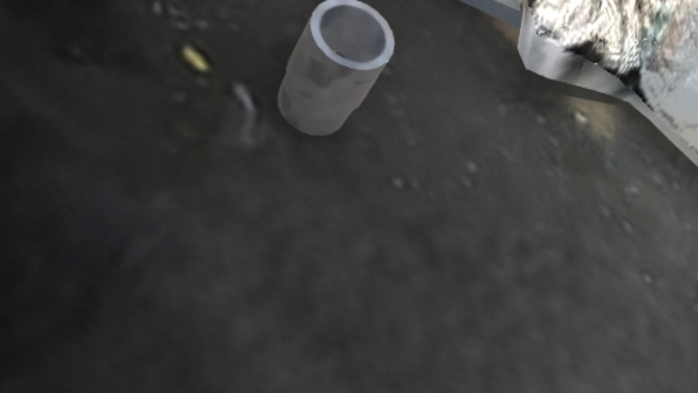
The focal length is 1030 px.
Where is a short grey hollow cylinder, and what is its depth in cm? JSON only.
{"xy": [327, 73], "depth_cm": 30.8}
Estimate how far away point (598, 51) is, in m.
0.379
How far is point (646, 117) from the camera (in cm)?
40.7
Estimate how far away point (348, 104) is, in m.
0.322
